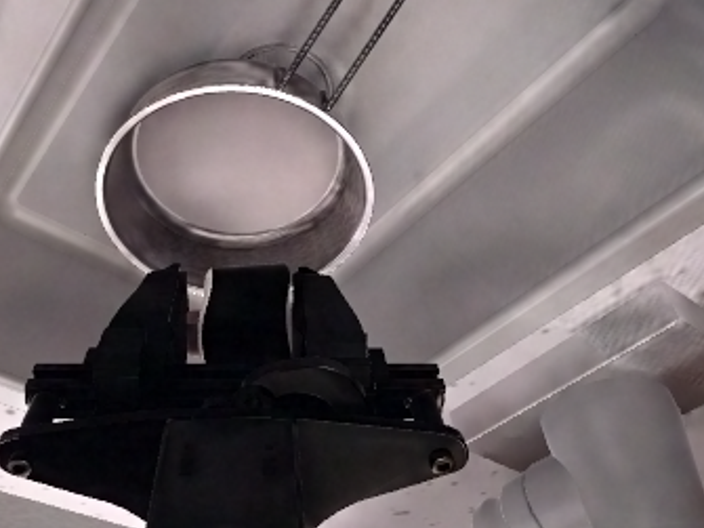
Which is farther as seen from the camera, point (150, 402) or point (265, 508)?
point (150, 402)

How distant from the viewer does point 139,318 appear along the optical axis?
6.62 inches

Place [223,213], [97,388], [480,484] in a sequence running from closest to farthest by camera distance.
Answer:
[97,388], [223,213], [480,484]

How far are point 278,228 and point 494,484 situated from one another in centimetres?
15.0

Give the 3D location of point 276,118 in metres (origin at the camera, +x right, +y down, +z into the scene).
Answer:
(-0.028, -0.053, 0.244)

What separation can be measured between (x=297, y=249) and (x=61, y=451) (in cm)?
14.8

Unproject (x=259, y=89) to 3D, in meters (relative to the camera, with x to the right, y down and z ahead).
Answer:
(-0.029, -0.053, 0.203)

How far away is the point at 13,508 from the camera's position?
1593mm

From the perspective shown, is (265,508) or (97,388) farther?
(97,388)

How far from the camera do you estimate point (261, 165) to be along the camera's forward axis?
0.26 meters

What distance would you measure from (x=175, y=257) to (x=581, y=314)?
149mm

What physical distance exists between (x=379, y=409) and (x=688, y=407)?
0.451 ft

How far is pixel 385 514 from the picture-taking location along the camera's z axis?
1.086ft

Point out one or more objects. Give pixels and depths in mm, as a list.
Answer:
- silver metal pan (259, 144): 251 mm

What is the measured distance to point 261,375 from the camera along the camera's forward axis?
0.15 m

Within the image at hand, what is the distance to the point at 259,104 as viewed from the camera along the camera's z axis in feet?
0.78

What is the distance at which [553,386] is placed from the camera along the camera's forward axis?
0.789ft

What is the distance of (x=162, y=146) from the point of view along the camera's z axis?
0.25 meters
